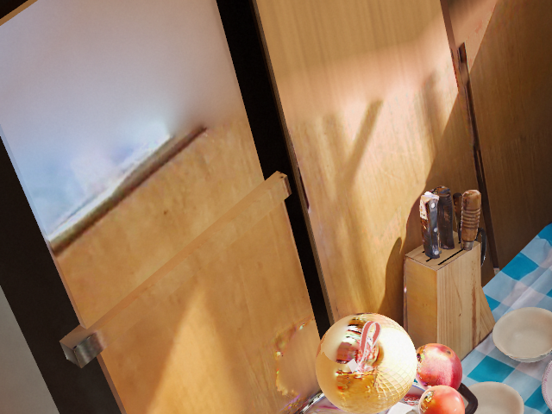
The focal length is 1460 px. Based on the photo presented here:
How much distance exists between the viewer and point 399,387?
2.155 m

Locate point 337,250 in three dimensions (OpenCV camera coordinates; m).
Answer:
(0.092, 0.065, 2.173)

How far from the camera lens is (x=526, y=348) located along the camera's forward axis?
238.0cm

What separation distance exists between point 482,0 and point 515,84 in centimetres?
20.2

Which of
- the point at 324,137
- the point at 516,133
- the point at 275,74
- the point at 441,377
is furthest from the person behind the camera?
the point at 516,133

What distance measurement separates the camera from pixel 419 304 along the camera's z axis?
7.641ft

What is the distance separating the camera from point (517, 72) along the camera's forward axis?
92.78 inches

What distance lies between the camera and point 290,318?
2.183 m

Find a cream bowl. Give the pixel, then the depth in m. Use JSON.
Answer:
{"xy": [522, 335], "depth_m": 2.399}

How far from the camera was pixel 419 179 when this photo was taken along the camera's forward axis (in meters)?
2.268

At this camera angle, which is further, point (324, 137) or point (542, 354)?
point (542, 354)

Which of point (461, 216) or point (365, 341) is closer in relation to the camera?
point (365, 341)

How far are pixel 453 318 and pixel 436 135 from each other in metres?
0.301

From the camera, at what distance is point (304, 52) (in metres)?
1.959

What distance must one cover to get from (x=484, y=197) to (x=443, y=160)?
154 millimetres

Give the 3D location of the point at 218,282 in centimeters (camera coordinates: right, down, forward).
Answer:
(-8.0, 10.5, 203.6)

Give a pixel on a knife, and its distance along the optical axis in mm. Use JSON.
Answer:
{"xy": [470, 220], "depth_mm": 2276}

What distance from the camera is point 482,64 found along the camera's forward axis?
227.4 centimetres

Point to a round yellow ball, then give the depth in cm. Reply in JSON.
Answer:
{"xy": [348, 353], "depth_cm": 213.8}

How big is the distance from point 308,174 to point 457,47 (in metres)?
0.337
